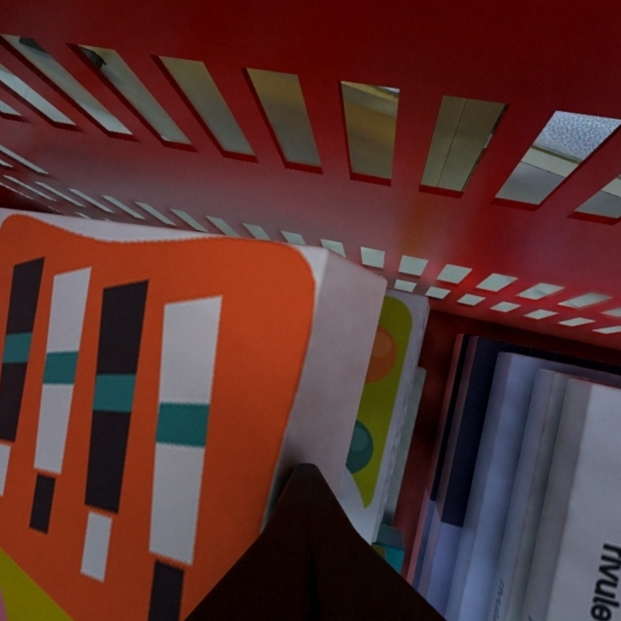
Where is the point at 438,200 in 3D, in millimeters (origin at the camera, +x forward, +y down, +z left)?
(115, -27, -32)

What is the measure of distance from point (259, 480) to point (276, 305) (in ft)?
0.127

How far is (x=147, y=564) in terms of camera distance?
11.5cm

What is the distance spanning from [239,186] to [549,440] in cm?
14.4

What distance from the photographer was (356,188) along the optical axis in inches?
4.73

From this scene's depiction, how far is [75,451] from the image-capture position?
5.40 inches

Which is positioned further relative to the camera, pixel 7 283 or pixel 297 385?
pixel 7 283

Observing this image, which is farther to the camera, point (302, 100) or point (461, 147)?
point (302, 100)

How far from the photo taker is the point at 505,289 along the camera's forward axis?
18.6cm

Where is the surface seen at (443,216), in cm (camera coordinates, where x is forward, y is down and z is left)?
(12.5, -2.5, -3.6)

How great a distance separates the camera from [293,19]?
65 mm

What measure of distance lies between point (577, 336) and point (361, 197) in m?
0.183

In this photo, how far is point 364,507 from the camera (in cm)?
20.7

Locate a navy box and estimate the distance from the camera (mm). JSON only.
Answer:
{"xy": [435, 474], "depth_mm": 245}

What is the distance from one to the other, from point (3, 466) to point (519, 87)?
0.181 metres

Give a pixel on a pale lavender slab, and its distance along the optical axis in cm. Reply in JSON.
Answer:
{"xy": [495, 508], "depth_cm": 19.4}

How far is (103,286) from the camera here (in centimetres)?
14.2

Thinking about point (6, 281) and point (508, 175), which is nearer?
point (508, 175)

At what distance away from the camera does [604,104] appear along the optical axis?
0.067 metres
